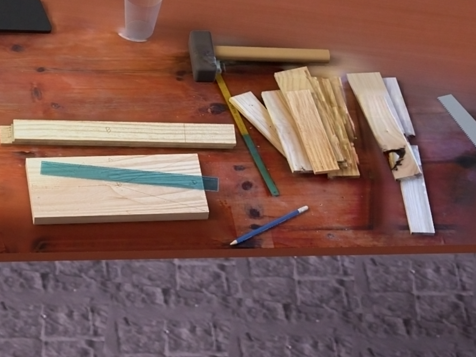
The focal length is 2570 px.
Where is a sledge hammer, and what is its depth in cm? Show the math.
Position in the image: (202, 71)
Edge pixels: (190, 56), (329, 56)
Size in the image = 329 - 190 = 139 px
Physical size ~ 26.7 cm
Depth = focal length * physical size / size in the image = 2570 * 26.7 / 139 = 493.7 cm
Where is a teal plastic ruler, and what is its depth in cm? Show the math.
Position in the image: (159, 180)
Edge pixels: (40, 167), (218, 184)
Size in the image = sqrt((218 - 40)**2 + (184 - 167)**2) = 179 px
Physical size ~ 31.3 cm
Depth = focal length * physical size / size in the image = 2570 * 31.3 / 179 = 449.4 cm
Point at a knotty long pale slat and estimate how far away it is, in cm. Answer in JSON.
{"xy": [388, 140], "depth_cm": 464.6}
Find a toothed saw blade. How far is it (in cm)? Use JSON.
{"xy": [463, 120], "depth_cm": 472.2}
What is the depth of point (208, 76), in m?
4.696
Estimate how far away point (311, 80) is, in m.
4.720
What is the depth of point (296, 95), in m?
4.677
